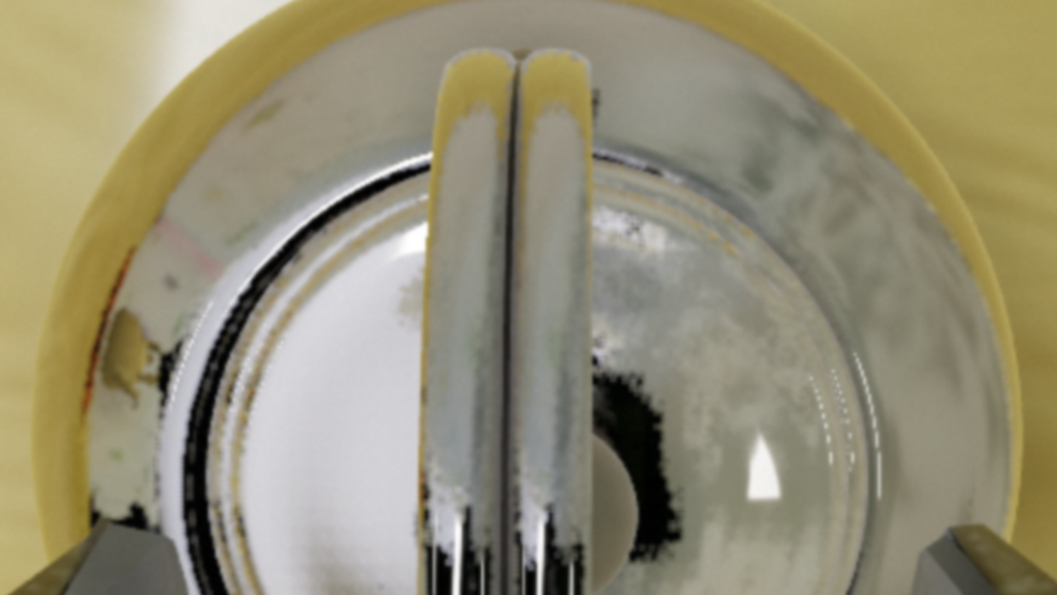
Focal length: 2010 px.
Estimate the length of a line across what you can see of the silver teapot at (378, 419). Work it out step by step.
Actual size ≈ 12.1 cm
Endpoints: (32, 419), (1020, 419)
Apparent size = 1020 − 32 = 988 px
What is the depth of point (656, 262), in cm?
22.5
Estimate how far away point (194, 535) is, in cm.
23.4
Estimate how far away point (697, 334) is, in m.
0.226
